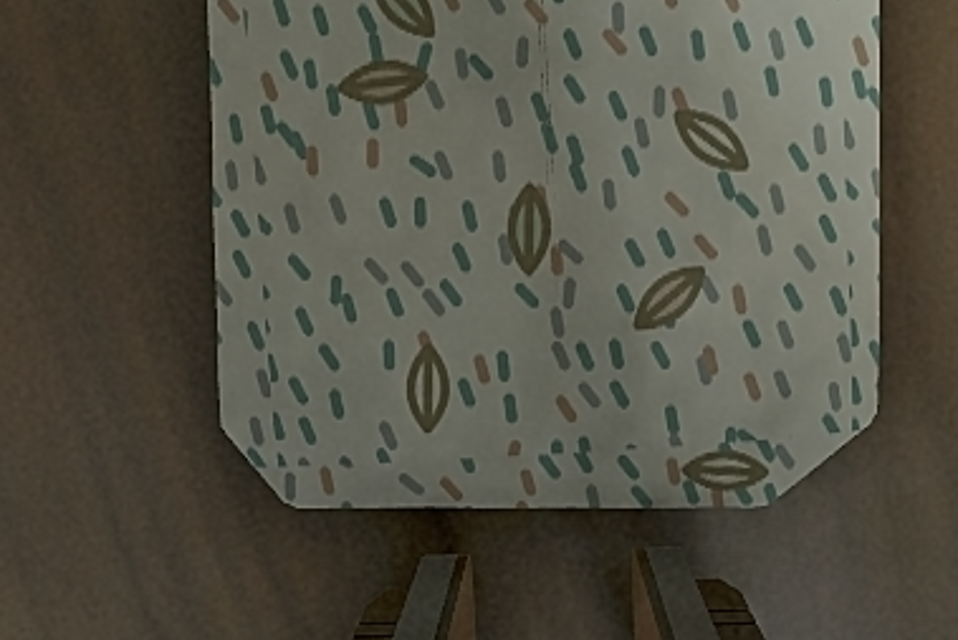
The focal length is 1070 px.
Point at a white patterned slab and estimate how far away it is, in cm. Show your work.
Position in the image: (623, 99)
Opposite edges: (210, 53), (879, 53)
Size in pixels = 879 - 210 = 669 px
True size ≈ 9.0 cm
Distance = focal length * true size / size in pixels = 1070 * 9.0 / 669 = 14.4 cm
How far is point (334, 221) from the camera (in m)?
0.144
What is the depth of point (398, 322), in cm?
14.5
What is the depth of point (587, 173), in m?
0.143
